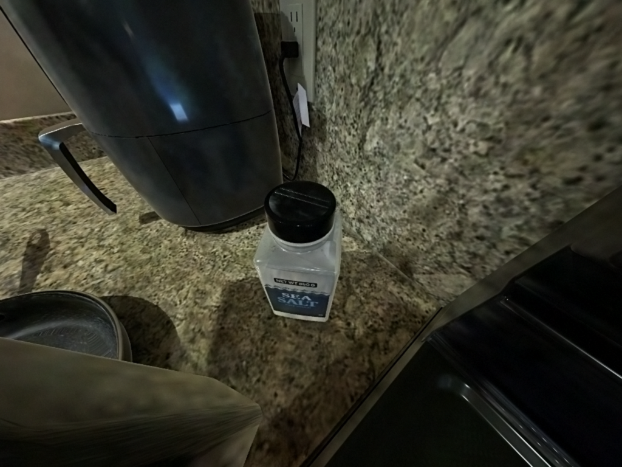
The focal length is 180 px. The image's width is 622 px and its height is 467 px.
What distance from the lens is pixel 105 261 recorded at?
0.30 m

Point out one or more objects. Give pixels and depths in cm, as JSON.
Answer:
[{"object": "air fryer", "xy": [127, 159], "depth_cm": 22.4}, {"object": "small white container", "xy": [299, 267], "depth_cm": 14.5}]

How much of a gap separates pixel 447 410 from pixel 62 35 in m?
0.44

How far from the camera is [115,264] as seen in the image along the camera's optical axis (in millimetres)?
292

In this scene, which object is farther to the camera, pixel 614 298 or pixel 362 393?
pixel 362 393

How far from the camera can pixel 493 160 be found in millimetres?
148

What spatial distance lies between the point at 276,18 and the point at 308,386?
0.48 meters

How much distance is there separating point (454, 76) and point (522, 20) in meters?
0.04

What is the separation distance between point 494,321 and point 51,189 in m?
0.79

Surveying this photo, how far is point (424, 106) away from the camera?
0.555 feet

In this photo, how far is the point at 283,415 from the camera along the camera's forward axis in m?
0.18

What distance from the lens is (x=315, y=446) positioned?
16.9 centimetres

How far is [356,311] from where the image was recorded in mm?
248

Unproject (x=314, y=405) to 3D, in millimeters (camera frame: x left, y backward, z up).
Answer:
(-4, -186, -174)

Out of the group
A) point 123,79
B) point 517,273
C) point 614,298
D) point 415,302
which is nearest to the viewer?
point 614,298

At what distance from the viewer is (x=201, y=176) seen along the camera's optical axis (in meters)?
0.25

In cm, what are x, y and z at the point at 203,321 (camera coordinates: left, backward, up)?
(13.9, -23.8, -11.3)

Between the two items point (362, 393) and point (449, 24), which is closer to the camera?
point (449, 24)
